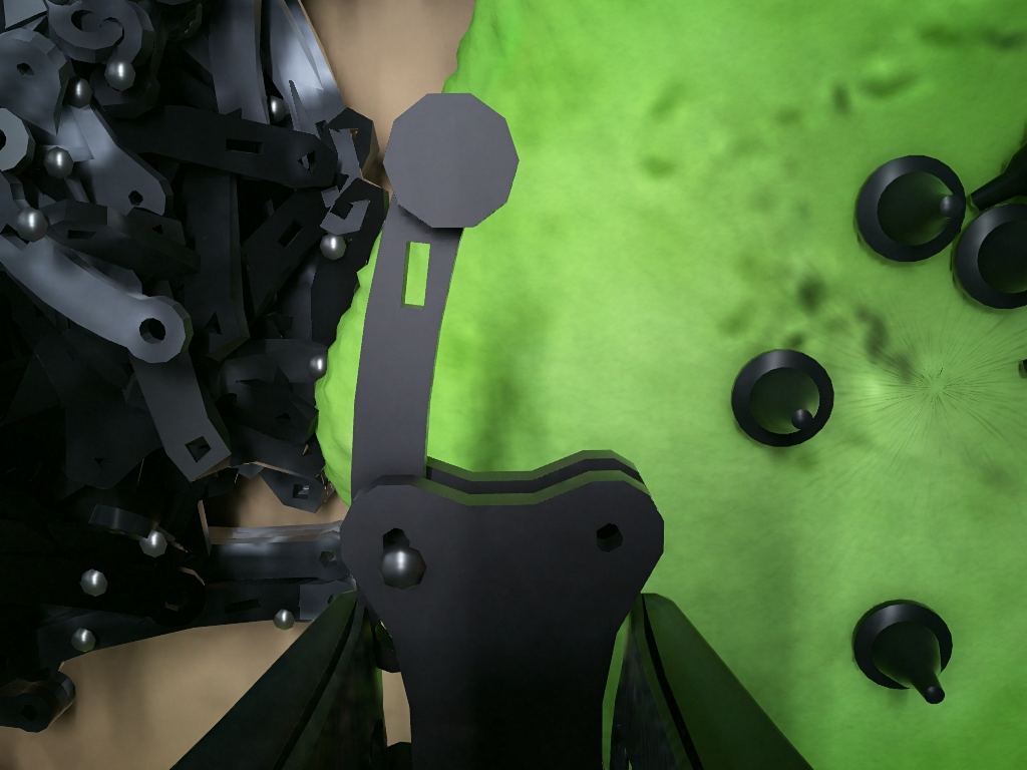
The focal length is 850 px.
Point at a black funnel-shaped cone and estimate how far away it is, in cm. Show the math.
Location: (789, 387)
Edges: (731, 398), (834, 398)
Size in pixels = 834 - 731 = 103 px
True size: about 1.6 cm
Depth = focal length * true size / size in pixels = 850 * 1.6 / 103 = 13.2 cm
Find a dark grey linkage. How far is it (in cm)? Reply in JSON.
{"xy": [548, 594], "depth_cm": 7.6}
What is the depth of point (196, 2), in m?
0.131
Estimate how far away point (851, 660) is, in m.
0.145
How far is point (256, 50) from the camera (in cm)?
14.2
